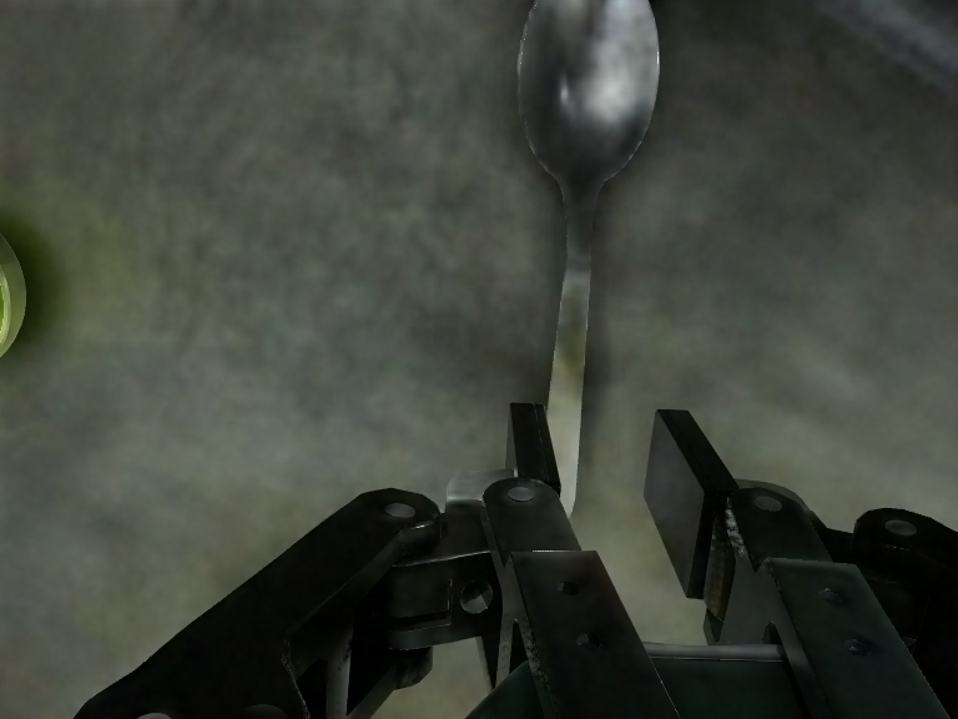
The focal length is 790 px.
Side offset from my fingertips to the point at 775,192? Right by 1.9 inches
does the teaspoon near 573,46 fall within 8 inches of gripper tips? Yes
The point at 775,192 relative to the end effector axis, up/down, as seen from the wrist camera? Up by 2.0 inches
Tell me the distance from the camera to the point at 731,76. About 7.3 inches
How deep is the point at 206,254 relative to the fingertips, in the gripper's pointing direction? About 1.3 inches
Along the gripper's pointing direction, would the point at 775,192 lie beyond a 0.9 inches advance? Yes
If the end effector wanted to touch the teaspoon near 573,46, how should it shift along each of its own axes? Left by 0.1 inches; up by 3.3 inches; forward by 1.6 inches
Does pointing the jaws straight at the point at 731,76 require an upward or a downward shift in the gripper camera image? Up
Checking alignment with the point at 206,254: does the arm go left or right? Left
